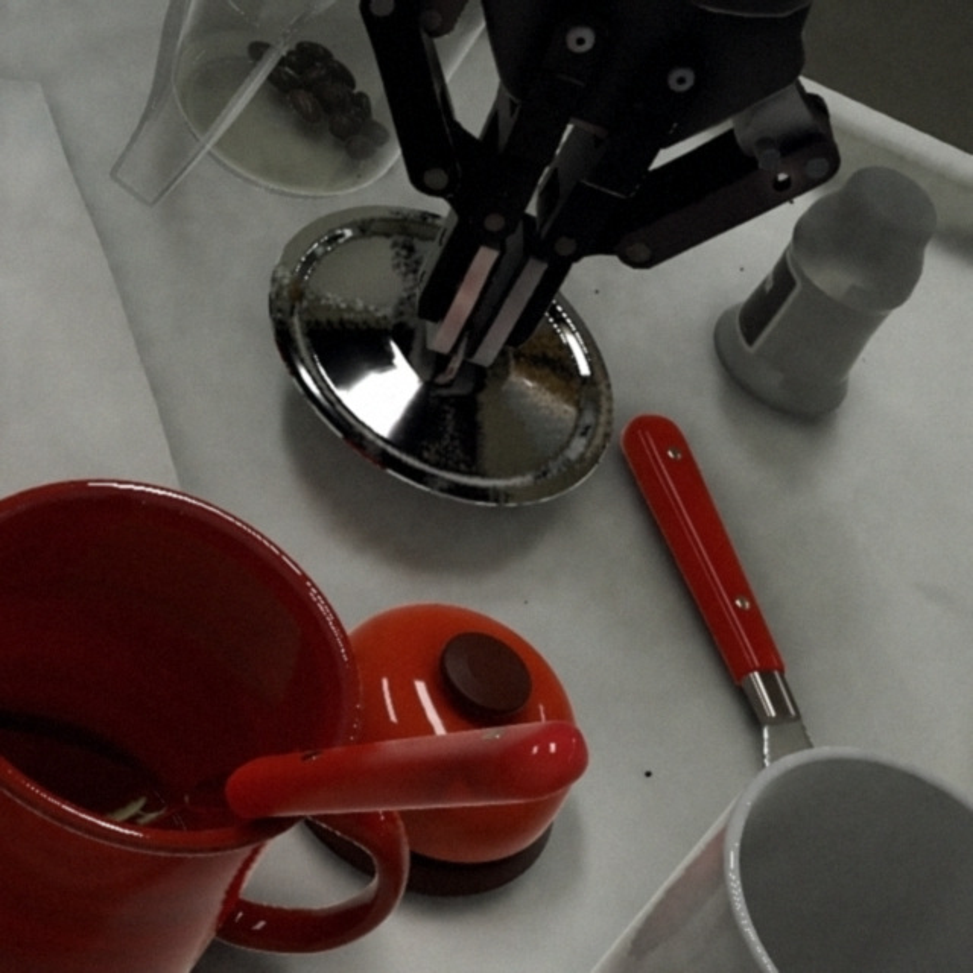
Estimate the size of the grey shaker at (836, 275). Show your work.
Physical size ≈ 7.8 cm
Endpoints: (754, 399), (904, 174)
Size in pixels = √((904 − 754)² + (399 − 174)²) = 270 px
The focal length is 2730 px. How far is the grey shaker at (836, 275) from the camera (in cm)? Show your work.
Depth = focal length × physical size / size in pixels = 2730 × 7.8 / 270 = 78.9 cm
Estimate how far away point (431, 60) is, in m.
0.650
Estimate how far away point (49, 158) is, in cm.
72.7
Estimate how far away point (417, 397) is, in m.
0.688
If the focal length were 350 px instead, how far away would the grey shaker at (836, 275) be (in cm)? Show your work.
Depth = focal length × physical size / size in pixels = 350 × 7.8 / 270 = 10.1 cm
